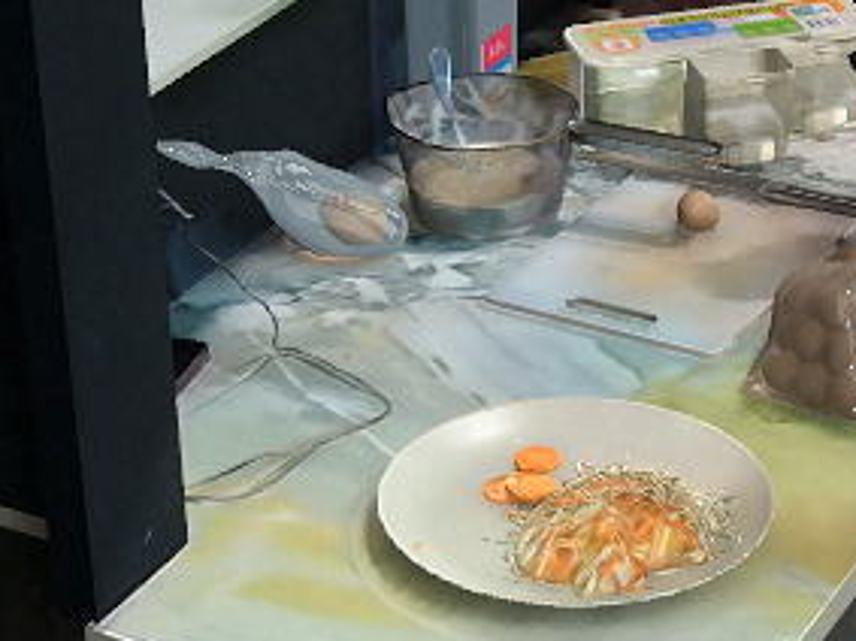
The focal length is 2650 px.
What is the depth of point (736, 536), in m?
1.697
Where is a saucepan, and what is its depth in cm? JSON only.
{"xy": [464, 204], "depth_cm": 208.6}
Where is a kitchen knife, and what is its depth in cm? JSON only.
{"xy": [806, 198], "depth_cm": 210.2}
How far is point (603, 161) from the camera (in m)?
2.193
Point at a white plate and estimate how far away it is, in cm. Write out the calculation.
Pixel: (591, 430)
Edge pixels: (378, 501), (774, 501)
Span in the image = 774 - 378 = 396 px
True span: about 25.6 cm
Distance from the camera = focal length * true span / span in the image = 2650 * 25.6 / 396 = 171.3 cm
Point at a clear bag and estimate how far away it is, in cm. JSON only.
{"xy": [313, 216], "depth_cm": 201.2}
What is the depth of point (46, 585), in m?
1.892
